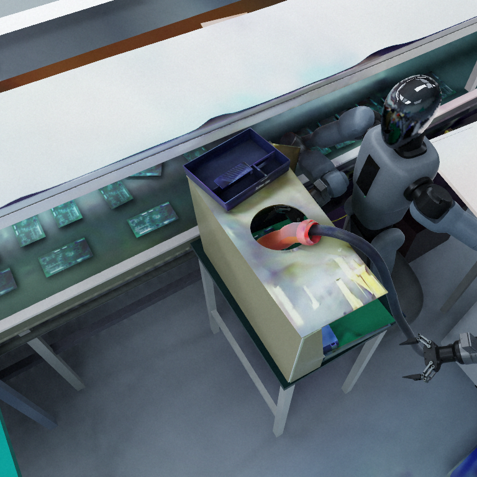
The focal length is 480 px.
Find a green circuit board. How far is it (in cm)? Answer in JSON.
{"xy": [49, 267], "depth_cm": 181.9}
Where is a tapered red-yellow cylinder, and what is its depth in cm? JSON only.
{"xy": [291, 233], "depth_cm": 140.7}
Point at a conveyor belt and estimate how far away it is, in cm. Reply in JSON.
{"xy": [108, 246], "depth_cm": 189.0}
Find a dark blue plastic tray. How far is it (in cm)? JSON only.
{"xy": [259, 164], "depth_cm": 153.0}
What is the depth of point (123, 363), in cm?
251.8
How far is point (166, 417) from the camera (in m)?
2.370
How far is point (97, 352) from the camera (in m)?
2.550
